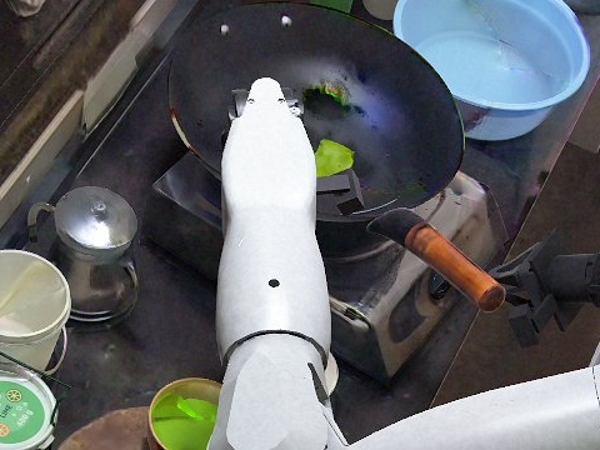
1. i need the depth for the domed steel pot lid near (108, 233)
About 2.35 m.
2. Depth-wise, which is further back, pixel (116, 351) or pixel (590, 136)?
Pixel (590, 136).
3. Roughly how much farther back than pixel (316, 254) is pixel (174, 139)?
About 0.79 m.
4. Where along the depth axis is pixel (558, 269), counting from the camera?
About 2.35 m.
